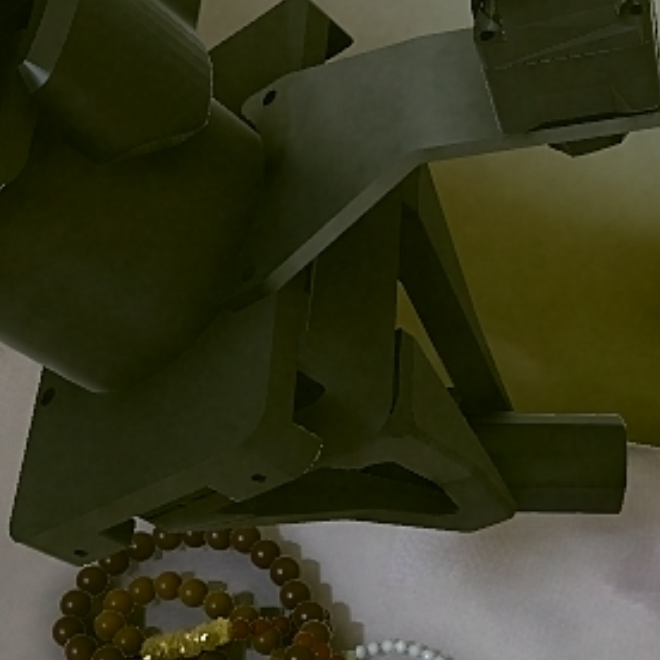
Q: How far does the dark brown bead bracelet near (304, 608) sit from the spot at (22, 120)? I need it in cm. Use a full sentence.
A: Between the spot at (22, 120) and the dark brown bead bracelet near (304, 608), the distance is 17.9 centimeters.
Q: How far does the spot at (563, 283) sit from the spot at (594, 455)? I need it in cm. Use a full sentence.
A: Between the spot at (594, 455) and the spot at (563, 283), the distance is 32.4 centimeters.
Q: How far does the spot at (187, 242) sit from the spot at (65, 225)? I need it in cm. Use a full sentence.
A: Between the spot at (65, 225) and the spot at (187, 242), the distance is 2.0 centimeters.
Q: How far does the spot at (228, 104) sit from the spot at (84, 400)? I need it in cm. Use a full sentence.
A: Between the spot at (84, 400) and the spot at (228, 104), the distance is 6.3 centimeters.
Q: Camera-to-spot at (65, 225) range? I need it in cm. Use a full sentence.
A: The image puts the spot at (65, 225) at a depth of 21.0 centimeters.
Q: What's the distance to the spot at (187, 242) from the camera position? I need it in cm. Use a full sentence.
A: The spot at (187, 242) has a depth from the camera of 22.0 centimeters.
Q: How far off is the dark brown bead bracelet near (304, 608) from whoever took this picture? I need it in cm. Use a full sentence.
A: The image puts the dark brown bead bracelet near (304, 608) at a depth of 33.8 centimeters.
Q: What is the range offset of the spot at (228, 104) behind the spot at (22, 120)? I need it in cm. Use a full sentence.
A: The spot at (228, 104) is farther from the camera than the spot at (22, 120) by 6.6 centimeters.
